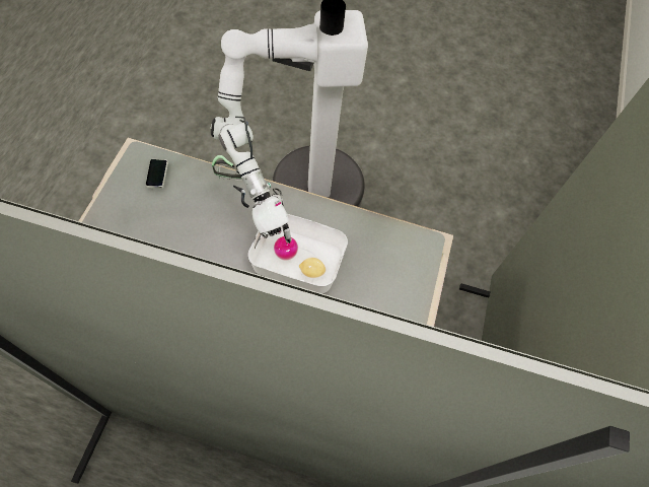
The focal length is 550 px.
(1) Which one is more in the foreground, the yellow lemon @ (308,265) or point (89,348)?
A) the yellow lemon @ (308,265)
B) point (89,348)
Solution: B
(2) How far does the camera sit from the pink apple @ (284,249)?
A) 1.7 m
B) 1.2 m
Solution: A
(3) Based on this photo, what's the distance between the pink apple @ (284,249) and the yellow lemon @ (308,265)?
A) 0.5 m
B) 0.2 m
C) 0.1 m
D) 0.3 m
Solution: C
(4) How much farther into the scene does point (51,416) lie than point (625,143)?
A) 0.7 m
B) 0.4 m
Solution: A
(5) What's the depth of point (181,391) in this frame?
A) 1.3 m
B) 2.9 m
Solution: A
(6) Depth of point (475,139) from the viewer?
A) 1.0 m
B) 1.8 m
C) 5.4 m
D) 3.1 m
Solution: D
(7) Does the gap between the lens and point (30,133) exceed 4.2 m?
A) Yes
B) No
Solution: B
(8) If you stretched a string from point (13,261) straight to point (51,416), how long would it be?
A) 0.9 m
B) 1.8 m
Solution: B
